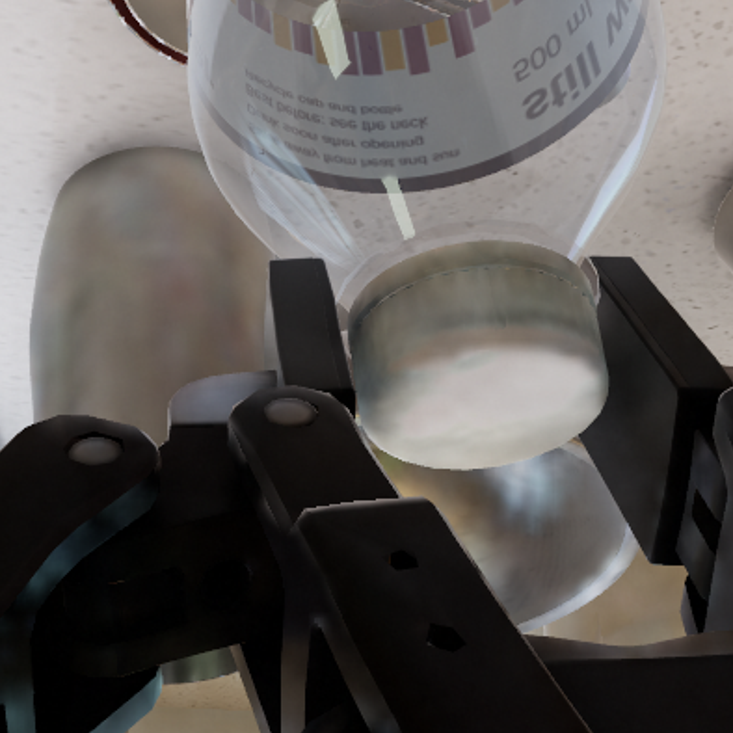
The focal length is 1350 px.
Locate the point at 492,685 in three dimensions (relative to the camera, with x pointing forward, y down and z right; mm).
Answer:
(88, 20, 8)

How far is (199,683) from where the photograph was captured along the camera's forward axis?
32.29 inches

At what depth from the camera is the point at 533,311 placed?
146mm

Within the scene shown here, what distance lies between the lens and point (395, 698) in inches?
3.43

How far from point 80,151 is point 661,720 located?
15.31 inches

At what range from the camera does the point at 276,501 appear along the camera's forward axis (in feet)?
0.371

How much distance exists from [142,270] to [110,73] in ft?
0.220

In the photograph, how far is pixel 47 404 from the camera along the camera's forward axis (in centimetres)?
40.9

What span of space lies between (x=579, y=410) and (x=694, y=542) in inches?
0.81

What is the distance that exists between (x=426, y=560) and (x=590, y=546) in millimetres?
488

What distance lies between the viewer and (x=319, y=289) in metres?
0.158

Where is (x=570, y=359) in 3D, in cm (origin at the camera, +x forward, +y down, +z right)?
(14.7, -0.1, 2.2)

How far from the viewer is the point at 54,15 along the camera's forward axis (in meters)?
0.406

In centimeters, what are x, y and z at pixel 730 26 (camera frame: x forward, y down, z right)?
(43.3, -10.8, 11.5)

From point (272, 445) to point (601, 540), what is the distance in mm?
463

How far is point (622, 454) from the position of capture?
0.158 metres

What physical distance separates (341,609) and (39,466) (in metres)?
0.035

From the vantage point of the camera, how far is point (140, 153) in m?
0.451
